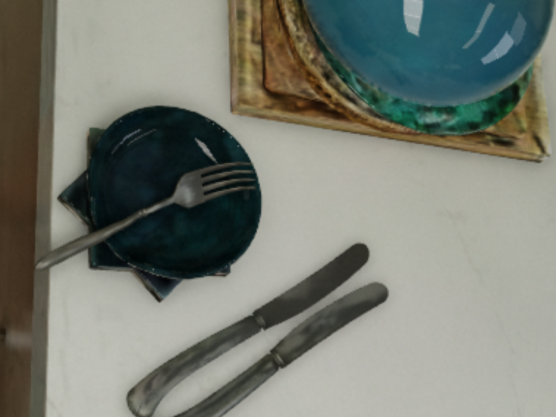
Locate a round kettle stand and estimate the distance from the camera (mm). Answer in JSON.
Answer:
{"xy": [320, 80], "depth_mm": 1188}

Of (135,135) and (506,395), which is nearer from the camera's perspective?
(135,135)

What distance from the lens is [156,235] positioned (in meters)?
1.110

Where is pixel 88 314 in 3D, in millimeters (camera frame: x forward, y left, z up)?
(1087, 129, -72)

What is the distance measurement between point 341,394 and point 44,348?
0.219 m

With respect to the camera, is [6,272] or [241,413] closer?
[241,413]

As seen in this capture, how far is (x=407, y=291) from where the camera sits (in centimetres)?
120.1

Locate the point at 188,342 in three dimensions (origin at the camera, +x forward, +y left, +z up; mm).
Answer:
(1110, 62, -94)

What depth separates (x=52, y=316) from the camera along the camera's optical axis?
107.6 centimetres

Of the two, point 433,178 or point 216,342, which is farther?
point 433,178

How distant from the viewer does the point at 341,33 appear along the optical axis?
113.0 centimetres

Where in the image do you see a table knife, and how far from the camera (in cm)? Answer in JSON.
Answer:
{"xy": [355, 257], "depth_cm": 118.5}

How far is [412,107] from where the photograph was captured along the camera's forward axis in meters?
1.205

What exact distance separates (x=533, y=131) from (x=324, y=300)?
248 millimetres

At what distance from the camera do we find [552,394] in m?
1.222

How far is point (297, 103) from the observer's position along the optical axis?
1199 mm

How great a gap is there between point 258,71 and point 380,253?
166mm

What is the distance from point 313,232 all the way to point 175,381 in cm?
17.0

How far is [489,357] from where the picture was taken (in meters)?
1.210
